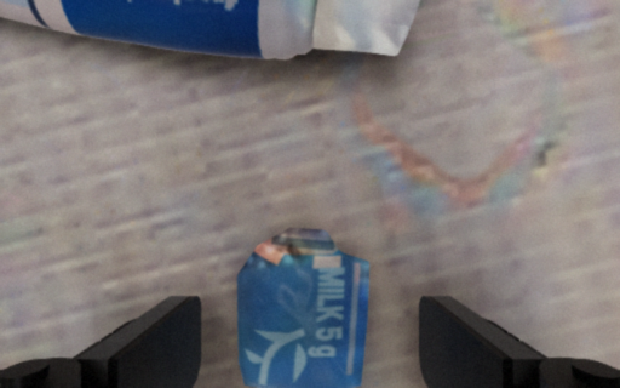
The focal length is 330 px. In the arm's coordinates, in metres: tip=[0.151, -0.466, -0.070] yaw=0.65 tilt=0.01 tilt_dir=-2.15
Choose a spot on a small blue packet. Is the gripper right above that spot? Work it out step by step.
Small blue packet: pixel (305, 342)
Going straight down, the gripper lands at: (310, 325)
Error right in the image ~ -0.001 m
Error up in the image ~ -0.005 m
Image right, in the arm's axes = (cos(yaw), sin(yaw)) = (cos(0.65), sin(0.65)) = (0.796, 0.605)
Image up, in the arm's axes = (-sin(yaw), cos(yaw)) = (-0.605, 0.796)
Move = error right * image right + error up * image up = -0.001 * (0.796, 0.605) + (-0.005) * (-0.605, 0.796) = (0.002, -0.005) m
New position = tip + move = (0.151, -0.466) + (0.002, -0.005) = (0.153, -0.471) m
Distance to move = sqrt(0.002**2 + (-0.005)**2) = 0.005 m
Lined up (within 0.02 m)? 0.005 < 0.02, so yes
